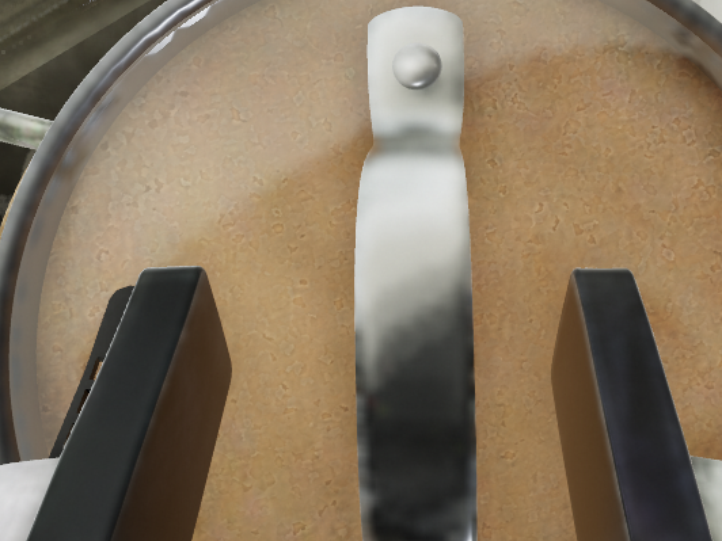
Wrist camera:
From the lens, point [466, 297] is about 9.5 cm away.
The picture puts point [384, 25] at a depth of 13.0 cm.
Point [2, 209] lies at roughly 22.9 cm from the camera.
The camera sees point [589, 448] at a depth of 7.6 cm.
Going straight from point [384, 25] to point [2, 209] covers 15.1 cm.
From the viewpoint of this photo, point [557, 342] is 9.3 cm away.
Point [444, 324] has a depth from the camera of 9.4 cm.
